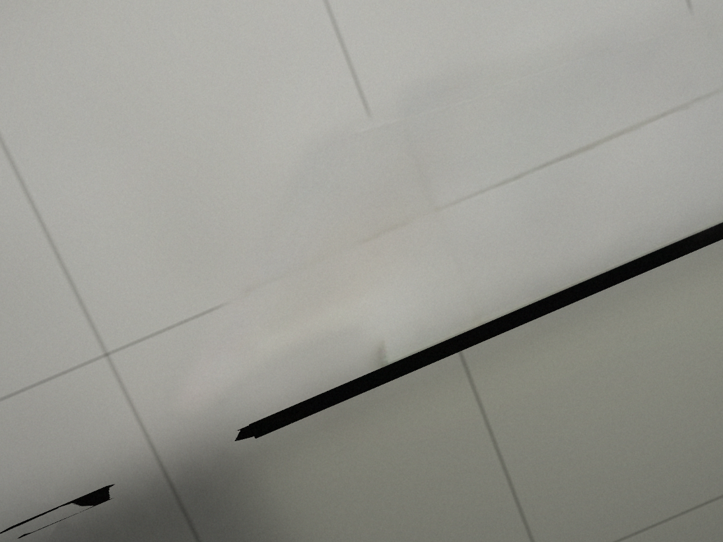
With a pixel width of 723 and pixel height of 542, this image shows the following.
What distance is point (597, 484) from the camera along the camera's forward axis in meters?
3.369

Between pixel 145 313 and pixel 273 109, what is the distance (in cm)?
26.0

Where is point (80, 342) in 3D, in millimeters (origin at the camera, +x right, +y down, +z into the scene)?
(-278, 71, 3044)

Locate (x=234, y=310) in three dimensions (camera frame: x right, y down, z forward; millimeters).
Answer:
(-127, 40, 3074)

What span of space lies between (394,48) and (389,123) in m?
0.088

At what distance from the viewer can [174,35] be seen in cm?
285.2

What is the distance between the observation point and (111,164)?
292.2 cm

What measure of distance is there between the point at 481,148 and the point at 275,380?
0.330 m

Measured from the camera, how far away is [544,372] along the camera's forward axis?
3245 millimetres

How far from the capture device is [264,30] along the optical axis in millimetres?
2876

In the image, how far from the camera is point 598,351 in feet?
10.654

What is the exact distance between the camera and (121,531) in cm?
321.4

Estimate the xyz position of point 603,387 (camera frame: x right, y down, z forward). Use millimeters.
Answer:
(258, 124, 3281)

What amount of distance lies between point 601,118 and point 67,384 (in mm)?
594

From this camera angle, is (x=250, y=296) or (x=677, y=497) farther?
(x=677, y=497)

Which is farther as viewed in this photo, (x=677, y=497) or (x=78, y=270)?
(x=677, y=497)

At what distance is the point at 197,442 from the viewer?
3.168 m

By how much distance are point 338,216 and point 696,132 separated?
14.82 inches

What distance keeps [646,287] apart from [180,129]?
1.879ft

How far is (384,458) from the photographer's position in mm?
3255

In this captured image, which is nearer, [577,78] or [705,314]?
[577,78]
